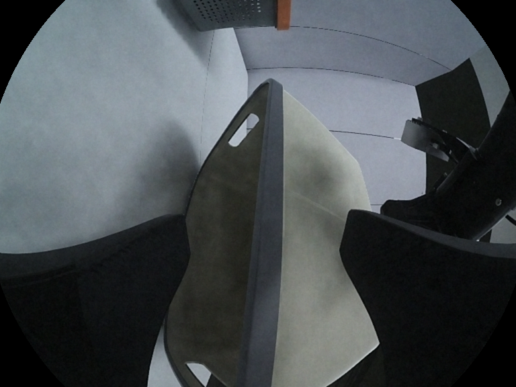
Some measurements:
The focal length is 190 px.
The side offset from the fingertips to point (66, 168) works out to 16.2 cm left.
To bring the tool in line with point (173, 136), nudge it left.
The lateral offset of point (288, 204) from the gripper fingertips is 1.6 cm right.
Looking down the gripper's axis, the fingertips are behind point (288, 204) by 4.7 cm.
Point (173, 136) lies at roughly 27.7 cm from the camera.
